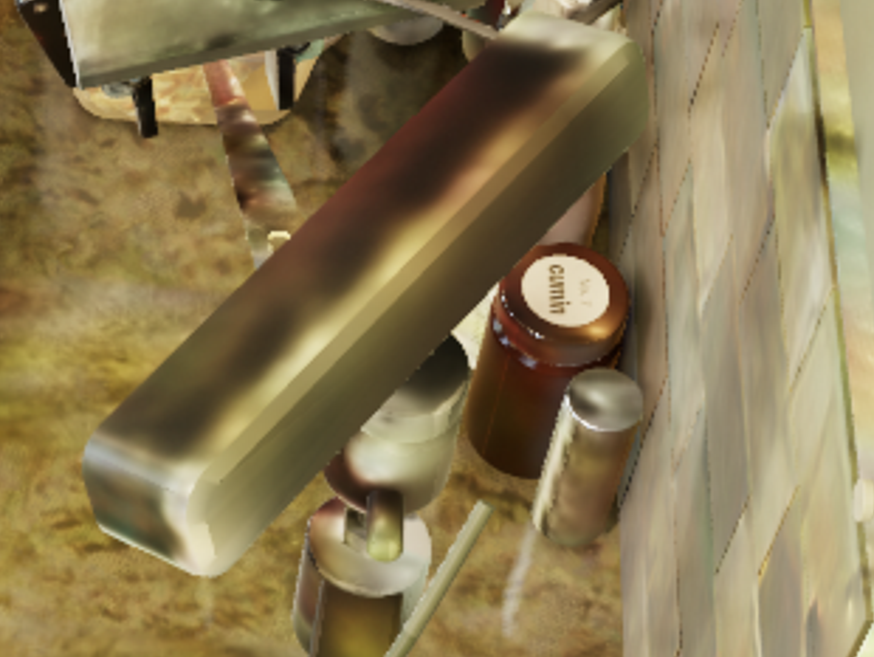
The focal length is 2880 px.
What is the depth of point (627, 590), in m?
1.04
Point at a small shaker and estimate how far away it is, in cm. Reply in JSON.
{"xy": [593, 441], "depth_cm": 101.2}
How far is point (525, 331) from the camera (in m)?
1.02
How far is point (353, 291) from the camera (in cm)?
63.5
